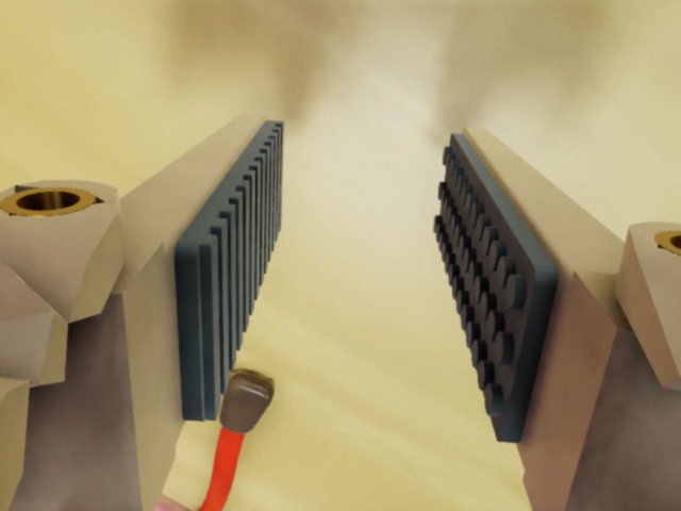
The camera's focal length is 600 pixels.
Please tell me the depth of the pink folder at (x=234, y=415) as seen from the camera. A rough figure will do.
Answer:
~17 centimeters
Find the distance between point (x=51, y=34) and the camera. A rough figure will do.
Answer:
~14 centimeters
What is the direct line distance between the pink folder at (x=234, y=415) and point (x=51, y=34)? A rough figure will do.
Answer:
~11 centimeters
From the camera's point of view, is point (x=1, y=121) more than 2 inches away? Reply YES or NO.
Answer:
YES
